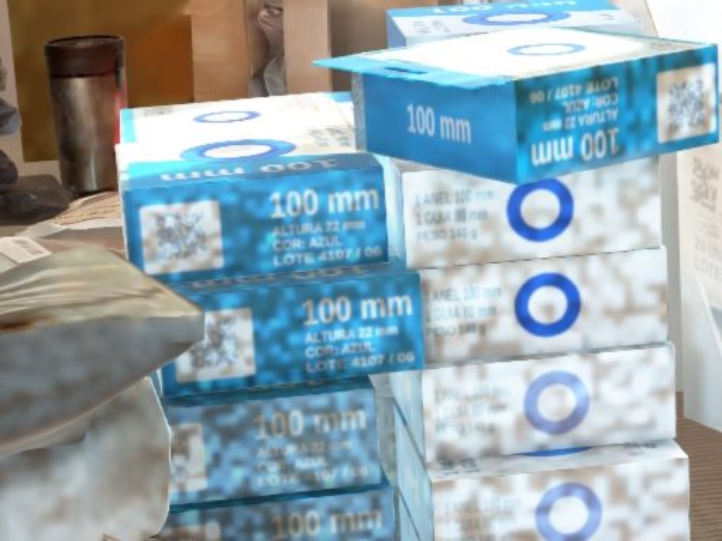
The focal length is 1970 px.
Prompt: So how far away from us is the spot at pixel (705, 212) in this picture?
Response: 1.199 metres

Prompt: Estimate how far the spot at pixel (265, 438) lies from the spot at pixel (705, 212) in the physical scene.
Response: 0.413 metres

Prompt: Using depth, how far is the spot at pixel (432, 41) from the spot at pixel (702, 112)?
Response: 0.160 metres

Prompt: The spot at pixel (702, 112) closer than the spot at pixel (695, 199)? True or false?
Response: True

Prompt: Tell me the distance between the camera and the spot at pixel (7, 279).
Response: 0.751 metres

